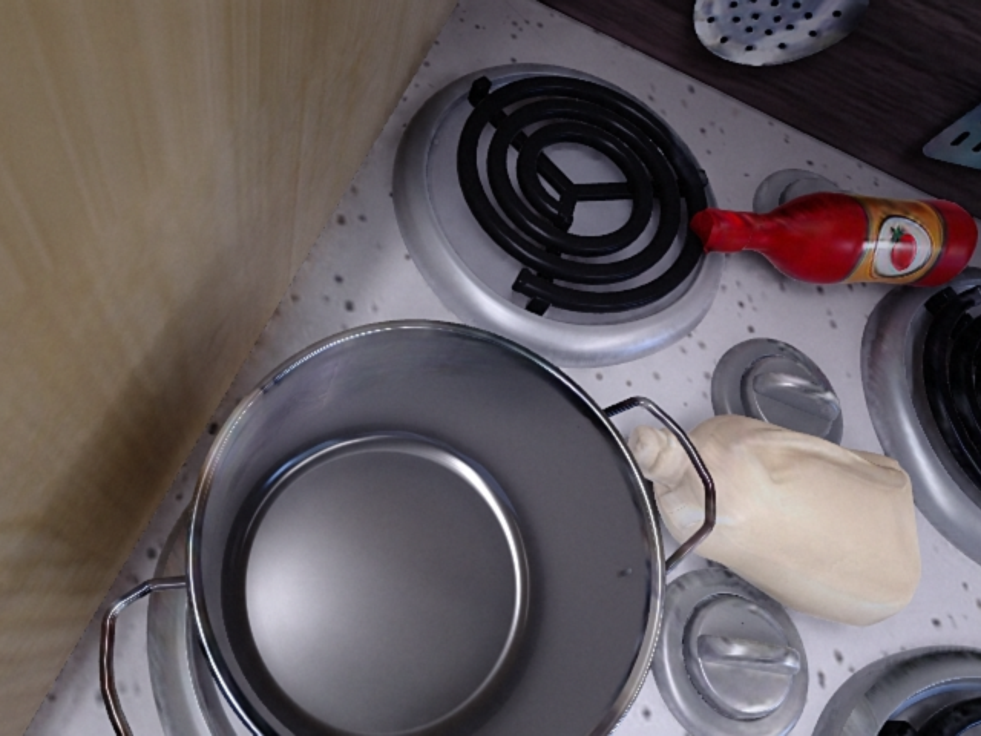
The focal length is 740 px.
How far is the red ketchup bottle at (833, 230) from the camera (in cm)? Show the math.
True span ~ 3.4 cm
Opposite edges: (833, 283), (834, 193)
Span in the image = sqrt((834 - 833)**2 + (283 - 193)**2) = 90 px
Distance from the camera = focal length * true span / span in the image = 740 * 3.4 / 90 = 28.0 cm
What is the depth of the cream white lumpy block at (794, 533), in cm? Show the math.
True span ~ 5.3 cm
Opposite edges: (776, 600), (822, 438)
Span in the image = sqrt((822 - 776)**2 + (600 - 438)**2) = 168 px
Distance from the camera = focal length * true span / span in the image = 740 * 5.3 / 168 = 23.3 cm
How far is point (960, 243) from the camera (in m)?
0.281
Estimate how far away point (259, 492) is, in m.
0.200
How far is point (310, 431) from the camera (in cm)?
19.8
